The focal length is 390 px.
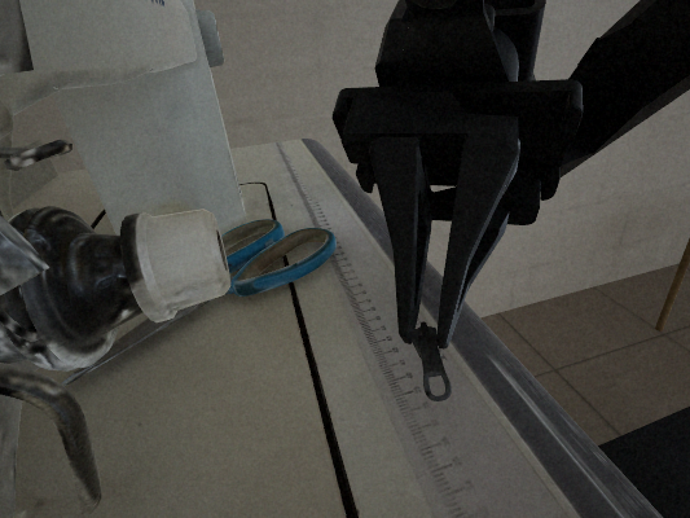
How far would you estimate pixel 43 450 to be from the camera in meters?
0.187

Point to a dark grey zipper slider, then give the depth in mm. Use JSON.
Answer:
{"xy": [430, 359], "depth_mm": 145}

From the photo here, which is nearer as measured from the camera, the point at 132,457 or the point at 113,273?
the point at 113,273

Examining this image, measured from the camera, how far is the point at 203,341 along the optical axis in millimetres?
242

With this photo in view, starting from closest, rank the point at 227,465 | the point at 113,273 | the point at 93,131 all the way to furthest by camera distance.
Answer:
the point at 113,273, the point at 227,465, the point at 93,131

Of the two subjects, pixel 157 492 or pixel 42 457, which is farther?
pixel 42 457

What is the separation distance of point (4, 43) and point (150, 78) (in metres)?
0.331

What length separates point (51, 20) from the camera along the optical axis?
0.098 m

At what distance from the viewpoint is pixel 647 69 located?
0.336m

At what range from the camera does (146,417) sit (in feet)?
0.644

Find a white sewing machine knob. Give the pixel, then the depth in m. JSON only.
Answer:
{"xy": [179, 280], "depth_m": 0.063}

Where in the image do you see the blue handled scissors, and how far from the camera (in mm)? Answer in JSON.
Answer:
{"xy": [255, 262], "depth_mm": 295}

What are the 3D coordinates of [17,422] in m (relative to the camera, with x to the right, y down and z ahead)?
(-0.065, 0.032, 0.082)

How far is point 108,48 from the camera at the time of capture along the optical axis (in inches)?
5.23

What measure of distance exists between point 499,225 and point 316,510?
0.457 feet

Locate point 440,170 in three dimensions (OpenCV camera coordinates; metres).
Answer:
(0.051, -0.047, 0.203)

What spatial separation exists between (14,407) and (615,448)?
0.854 meters

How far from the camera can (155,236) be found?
2.48 inches

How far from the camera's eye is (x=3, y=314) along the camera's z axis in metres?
0.050

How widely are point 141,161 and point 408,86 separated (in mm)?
260
